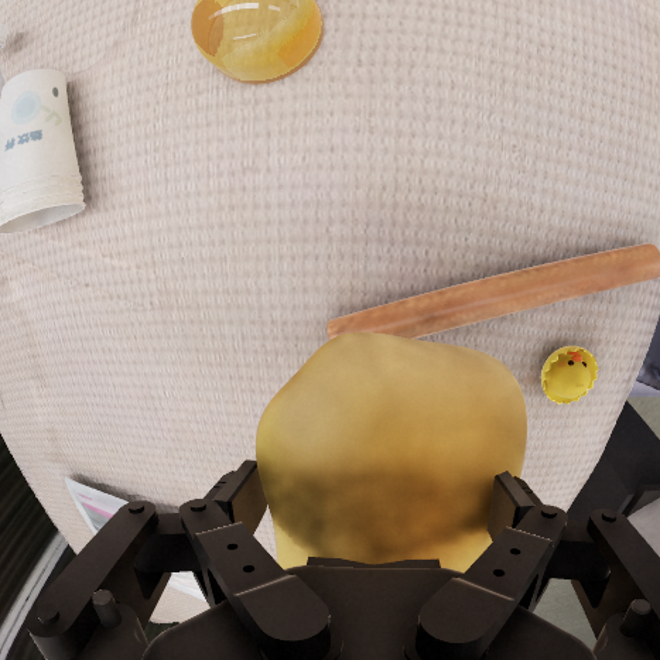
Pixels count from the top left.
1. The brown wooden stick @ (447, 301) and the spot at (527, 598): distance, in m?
0.177
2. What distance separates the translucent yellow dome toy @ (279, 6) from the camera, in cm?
14.0
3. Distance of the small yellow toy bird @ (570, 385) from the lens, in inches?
8.7
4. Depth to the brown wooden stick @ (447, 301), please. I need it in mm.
220
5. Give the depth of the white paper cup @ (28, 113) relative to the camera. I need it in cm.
16.6
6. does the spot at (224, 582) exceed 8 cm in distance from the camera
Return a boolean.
False
